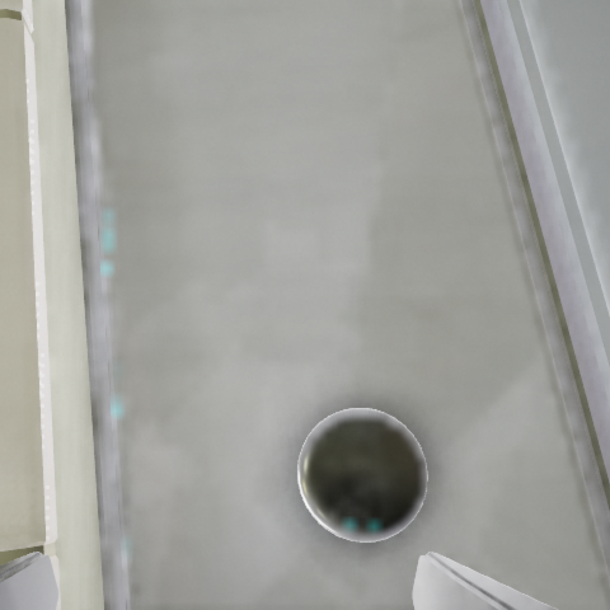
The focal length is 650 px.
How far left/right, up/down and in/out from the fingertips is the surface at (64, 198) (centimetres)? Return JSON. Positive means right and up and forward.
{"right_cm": -5.9, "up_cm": 1.6, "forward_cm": 12.9}
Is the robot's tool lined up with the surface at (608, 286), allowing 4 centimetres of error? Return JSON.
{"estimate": false}
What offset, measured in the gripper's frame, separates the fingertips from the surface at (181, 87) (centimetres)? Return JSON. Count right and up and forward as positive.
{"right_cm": -2.0, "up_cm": 4.9, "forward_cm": 14.1}
